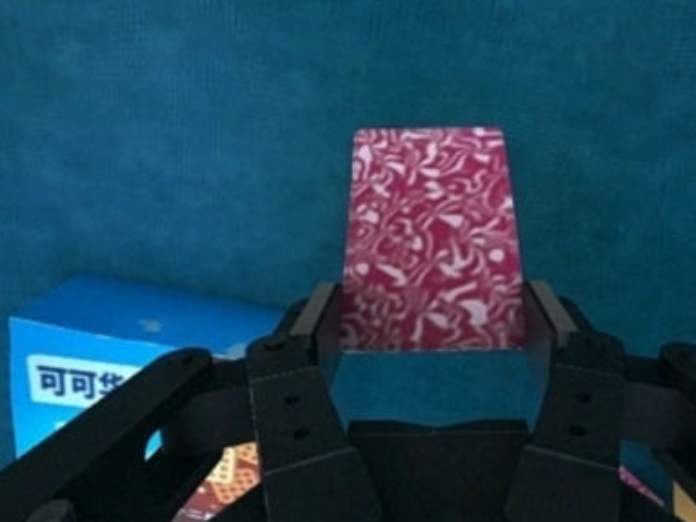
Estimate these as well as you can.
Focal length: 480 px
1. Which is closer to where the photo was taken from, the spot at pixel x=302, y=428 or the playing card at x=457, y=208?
The spot at pixel x=302, y=428
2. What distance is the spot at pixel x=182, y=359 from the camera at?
11 centimeters
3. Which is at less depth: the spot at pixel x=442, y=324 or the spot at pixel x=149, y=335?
The spot at pixel x=442, y=324
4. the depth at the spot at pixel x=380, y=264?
16 centimeters
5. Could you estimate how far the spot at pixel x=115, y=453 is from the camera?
9 centimeters
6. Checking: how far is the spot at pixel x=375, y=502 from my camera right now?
6 centimeters
